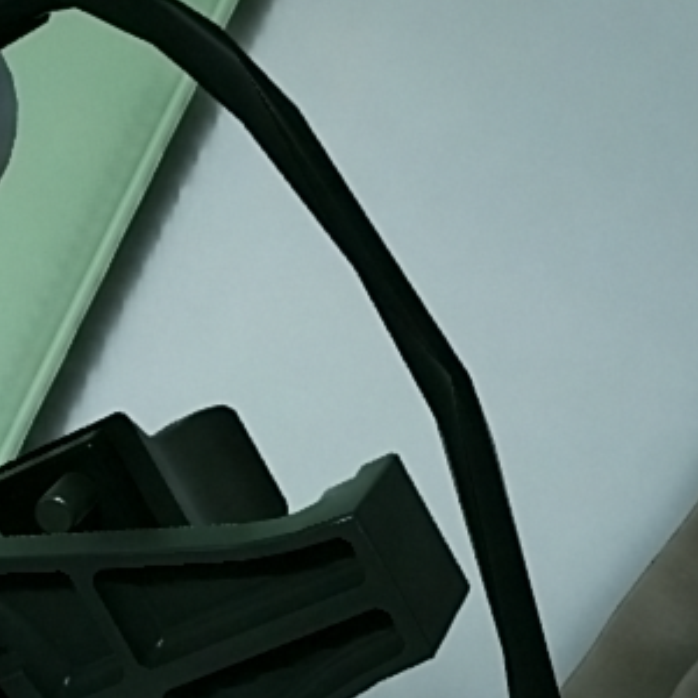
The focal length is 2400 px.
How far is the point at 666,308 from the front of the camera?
0.54 metres

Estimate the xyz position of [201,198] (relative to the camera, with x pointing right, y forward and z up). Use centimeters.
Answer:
(-3.3, 53.8, 3.4)

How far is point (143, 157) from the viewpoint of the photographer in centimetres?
52.1

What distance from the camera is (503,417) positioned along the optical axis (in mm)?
536

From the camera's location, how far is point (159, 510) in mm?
307

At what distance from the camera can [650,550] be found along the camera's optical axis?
534mm

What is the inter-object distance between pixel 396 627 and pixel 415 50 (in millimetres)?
289

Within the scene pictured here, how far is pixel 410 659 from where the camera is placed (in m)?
0.28

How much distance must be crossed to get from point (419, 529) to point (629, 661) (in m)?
0.25

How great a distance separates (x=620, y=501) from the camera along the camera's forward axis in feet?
1.76

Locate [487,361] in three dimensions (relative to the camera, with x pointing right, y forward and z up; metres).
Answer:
(0.031, 0.538, -0.003)

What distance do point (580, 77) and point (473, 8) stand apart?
0.095 ft

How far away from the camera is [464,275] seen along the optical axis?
0.54 metres

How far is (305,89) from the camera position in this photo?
1.784ft

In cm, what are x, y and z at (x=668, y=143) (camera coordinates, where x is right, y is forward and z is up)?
(7.2, 54.9, 4.7)
